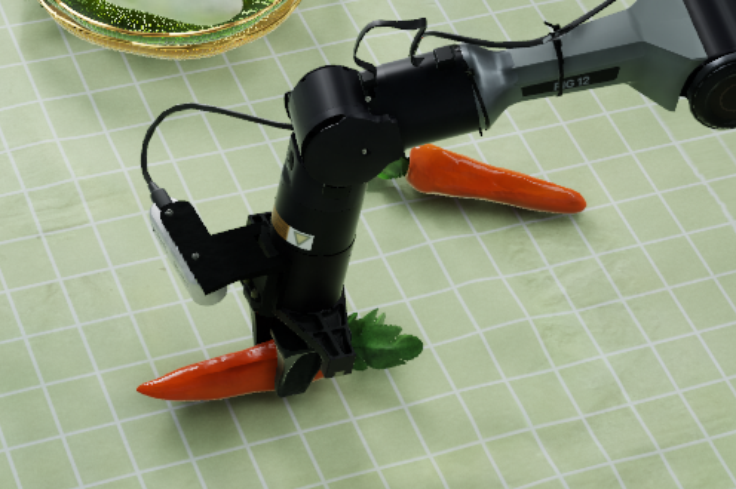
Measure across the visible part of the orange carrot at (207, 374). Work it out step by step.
True span ≈ 2.9 cm
Endpoints: (203, 360), (216, 399)
Span in pixels = sqrt((216 - 203)^2 + (399 - 360)^2) = 41 px
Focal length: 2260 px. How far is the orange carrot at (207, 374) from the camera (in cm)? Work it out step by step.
Distance from the camera = focal length * true span / span in pixels = 2260 * 2.9 / 41 = 159.9 cm
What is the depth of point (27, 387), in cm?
158.3
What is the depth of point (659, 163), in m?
1.807
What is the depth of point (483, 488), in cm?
156.1
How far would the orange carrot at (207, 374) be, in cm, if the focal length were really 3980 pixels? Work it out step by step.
Distance from the camera = focal length * true span / span in pixels = 3980 * 2.9 / 41 = 281.5 cm
